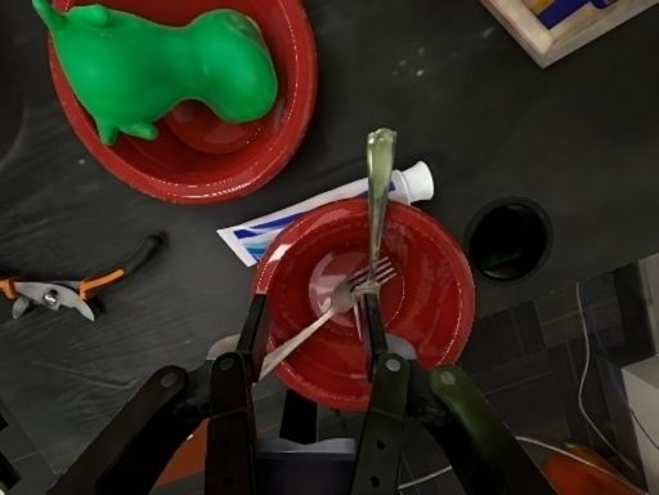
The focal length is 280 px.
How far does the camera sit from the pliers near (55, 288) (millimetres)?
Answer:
248 mm.
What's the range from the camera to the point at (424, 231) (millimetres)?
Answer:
202 mm.
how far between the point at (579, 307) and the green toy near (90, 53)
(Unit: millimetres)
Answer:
1431 mm.
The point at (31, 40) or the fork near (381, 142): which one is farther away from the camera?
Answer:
The point at (31, 40).
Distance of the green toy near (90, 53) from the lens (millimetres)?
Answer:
142 mm.
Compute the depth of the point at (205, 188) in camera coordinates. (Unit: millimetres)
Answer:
194 mm.
